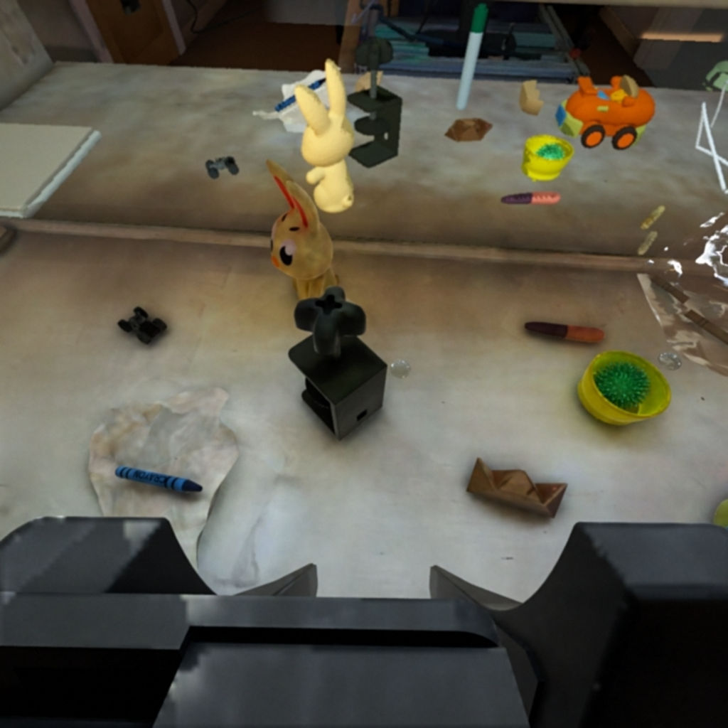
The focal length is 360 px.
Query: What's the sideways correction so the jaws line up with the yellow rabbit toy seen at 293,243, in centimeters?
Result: 6.3cm left
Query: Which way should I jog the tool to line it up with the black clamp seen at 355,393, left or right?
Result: left
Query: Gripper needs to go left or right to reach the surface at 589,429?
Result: right
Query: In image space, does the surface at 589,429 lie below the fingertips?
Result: nope
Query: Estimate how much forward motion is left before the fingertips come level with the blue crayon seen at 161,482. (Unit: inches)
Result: ~3.2in
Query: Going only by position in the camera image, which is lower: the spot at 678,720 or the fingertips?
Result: the spot at 678,720
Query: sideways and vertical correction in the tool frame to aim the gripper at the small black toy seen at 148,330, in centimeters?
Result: 20.7cm left / 3.9cm up
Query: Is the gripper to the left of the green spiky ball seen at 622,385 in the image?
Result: yep
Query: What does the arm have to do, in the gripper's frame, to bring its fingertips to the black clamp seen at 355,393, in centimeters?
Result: 1.2cm left / 2.4cm up / 11.5cm forward
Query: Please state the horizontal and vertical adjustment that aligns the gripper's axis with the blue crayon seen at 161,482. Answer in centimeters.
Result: 13.5cm left / 2.4cm down
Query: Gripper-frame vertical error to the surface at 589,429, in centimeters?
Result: 2.8cm down
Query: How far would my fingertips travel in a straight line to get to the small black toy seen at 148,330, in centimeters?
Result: ~29.9cm
